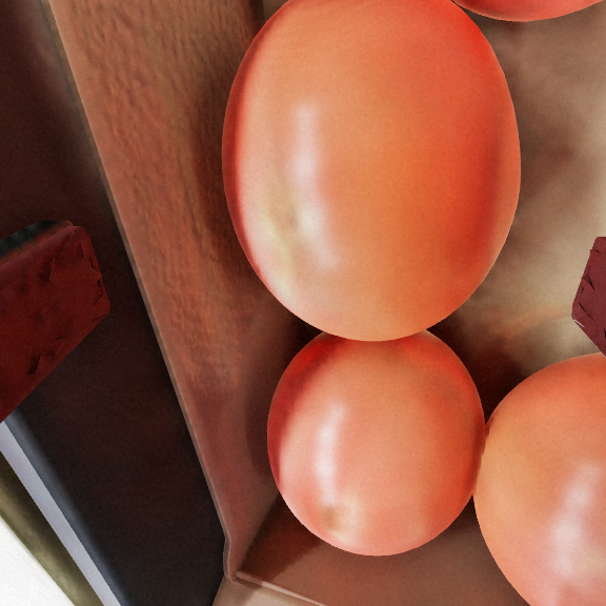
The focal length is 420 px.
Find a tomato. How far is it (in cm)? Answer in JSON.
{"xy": [379, 467], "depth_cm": 12.9}
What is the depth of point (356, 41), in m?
0.08
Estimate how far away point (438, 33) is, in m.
0.09
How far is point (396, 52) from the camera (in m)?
0.08
